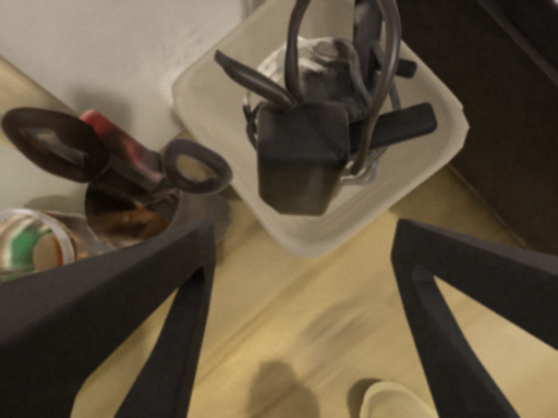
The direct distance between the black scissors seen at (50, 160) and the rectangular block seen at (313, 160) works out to 0.12 m.
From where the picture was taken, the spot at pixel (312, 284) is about 0.27 m away.
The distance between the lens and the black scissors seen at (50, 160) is 0.15 m.
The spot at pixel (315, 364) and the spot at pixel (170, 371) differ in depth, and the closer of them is the spot at pixel (170, 371).
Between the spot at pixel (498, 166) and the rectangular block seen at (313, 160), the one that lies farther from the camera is the spot at pixel (498, 166).
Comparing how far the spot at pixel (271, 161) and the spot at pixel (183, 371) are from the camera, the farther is the spot at pixel (271, 161).
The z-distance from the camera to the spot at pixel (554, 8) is 0.10 m.
